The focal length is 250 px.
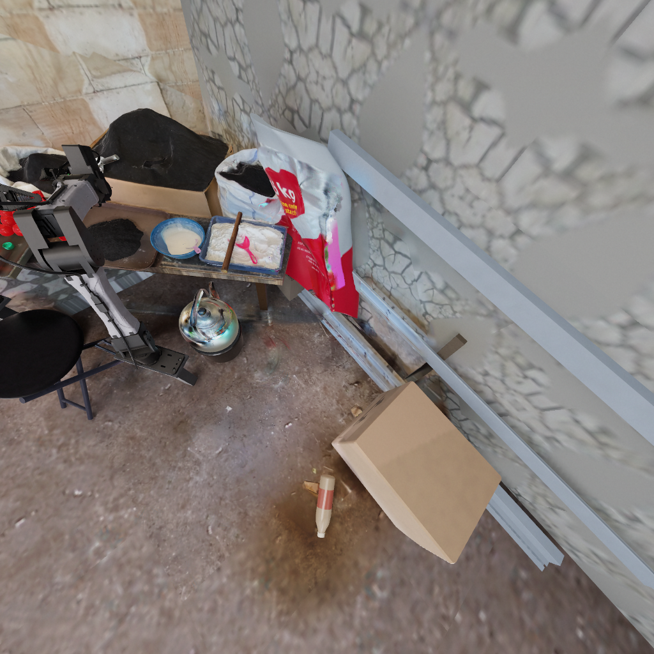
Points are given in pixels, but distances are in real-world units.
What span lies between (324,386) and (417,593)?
2.872 feet

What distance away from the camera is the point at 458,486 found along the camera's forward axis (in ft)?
2.601

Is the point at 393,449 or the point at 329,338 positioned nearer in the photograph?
the point at 393,449

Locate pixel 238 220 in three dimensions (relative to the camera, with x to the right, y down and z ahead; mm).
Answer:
(-370, -447, 1035)

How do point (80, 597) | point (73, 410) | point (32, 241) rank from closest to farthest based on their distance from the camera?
point (32, 241), point (80, 597), point (73, 410)

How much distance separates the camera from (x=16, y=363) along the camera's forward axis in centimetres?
78.1

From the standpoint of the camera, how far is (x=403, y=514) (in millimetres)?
789

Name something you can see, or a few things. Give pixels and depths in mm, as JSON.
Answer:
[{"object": "plastic bottle", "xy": [327, 501], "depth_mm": 1001}, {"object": "steel kettle", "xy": [214, 319], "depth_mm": 961}, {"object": "cardboard box", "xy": [449, 471], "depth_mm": 807}, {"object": "black stool", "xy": [41, 365], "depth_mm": 789}]

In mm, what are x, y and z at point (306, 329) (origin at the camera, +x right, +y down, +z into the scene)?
(-112, 12, 1381)

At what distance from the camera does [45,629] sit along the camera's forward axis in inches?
31.80

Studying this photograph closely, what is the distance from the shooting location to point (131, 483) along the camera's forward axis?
39.45 inches

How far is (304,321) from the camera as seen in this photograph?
1.399 metres

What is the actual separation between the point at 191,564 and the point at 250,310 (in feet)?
3.521

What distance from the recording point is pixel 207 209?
3.566ft

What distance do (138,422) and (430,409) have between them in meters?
1.229

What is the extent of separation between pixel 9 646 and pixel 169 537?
47.8cm

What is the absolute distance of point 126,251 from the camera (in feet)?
3.148

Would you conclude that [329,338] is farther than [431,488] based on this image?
Yes
